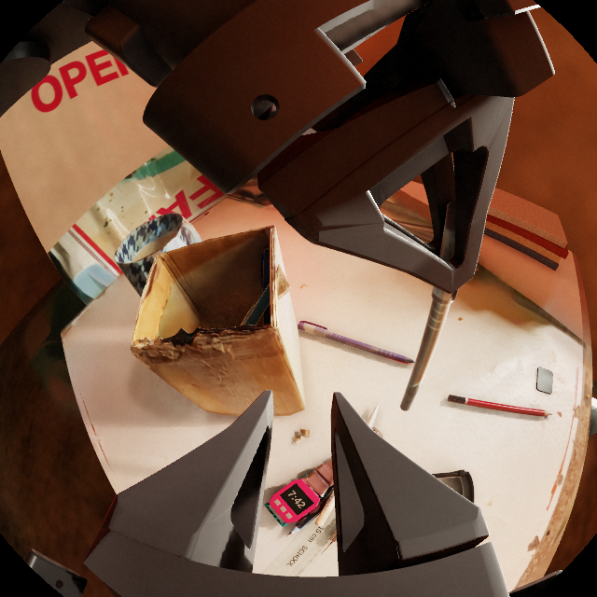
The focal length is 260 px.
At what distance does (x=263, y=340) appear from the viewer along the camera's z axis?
0.163 meters

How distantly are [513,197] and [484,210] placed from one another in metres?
0.576

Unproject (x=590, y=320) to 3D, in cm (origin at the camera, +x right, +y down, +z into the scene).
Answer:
(132.6, 9.9, 64.3)

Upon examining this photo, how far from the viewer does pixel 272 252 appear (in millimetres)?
200

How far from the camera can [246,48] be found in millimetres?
15

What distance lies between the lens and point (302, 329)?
34.4 cm

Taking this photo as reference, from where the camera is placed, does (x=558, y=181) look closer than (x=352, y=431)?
No

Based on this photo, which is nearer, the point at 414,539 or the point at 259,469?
the point at 414,539

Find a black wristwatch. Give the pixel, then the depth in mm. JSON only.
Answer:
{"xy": [466, 491], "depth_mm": 175}

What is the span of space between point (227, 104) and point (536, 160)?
1.084 meters

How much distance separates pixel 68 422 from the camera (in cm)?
98.0

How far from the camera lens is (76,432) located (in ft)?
3.091

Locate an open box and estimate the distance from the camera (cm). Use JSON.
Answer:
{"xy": [215, 298], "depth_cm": 28.5}

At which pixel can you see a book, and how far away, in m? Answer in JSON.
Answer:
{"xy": [489, 232], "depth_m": 0.428}

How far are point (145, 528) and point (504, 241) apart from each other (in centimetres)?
61.0

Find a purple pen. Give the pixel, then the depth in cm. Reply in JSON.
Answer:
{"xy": [359, 344], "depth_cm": 31.4}

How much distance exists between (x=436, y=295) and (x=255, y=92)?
0.356 ft

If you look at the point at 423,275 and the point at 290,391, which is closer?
the point at 423,275

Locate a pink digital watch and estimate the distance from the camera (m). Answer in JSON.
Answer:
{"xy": [293, 496], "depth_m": 0.202}

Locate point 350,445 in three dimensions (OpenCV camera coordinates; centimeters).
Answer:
(1.4, 4.0, 6.2)

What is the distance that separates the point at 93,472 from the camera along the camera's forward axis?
80.3cm

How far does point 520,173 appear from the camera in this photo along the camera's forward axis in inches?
24.56
